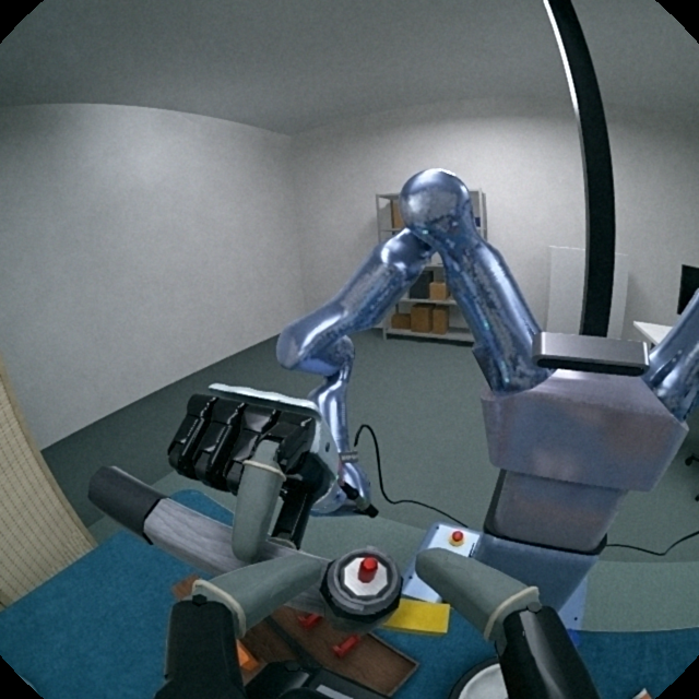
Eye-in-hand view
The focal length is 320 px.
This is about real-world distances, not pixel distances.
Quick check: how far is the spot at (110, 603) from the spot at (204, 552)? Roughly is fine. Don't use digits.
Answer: Forty-nine centimetres
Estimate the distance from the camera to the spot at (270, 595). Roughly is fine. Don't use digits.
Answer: Seven centimetres
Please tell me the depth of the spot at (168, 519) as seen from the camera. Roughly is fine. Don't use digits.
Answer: Twelve centimetres
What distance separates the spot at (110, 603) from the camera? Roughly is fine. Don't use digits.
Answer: Twenty-nine centimetres
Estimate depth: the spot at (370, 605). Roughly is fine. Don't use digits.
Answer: Nine centimetres
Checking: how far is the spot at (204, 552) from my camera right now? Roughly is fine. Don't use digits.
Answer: Eleven centimetres
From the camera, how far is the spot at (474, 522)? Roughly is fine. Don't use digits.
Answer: One hundred thirty centimetres
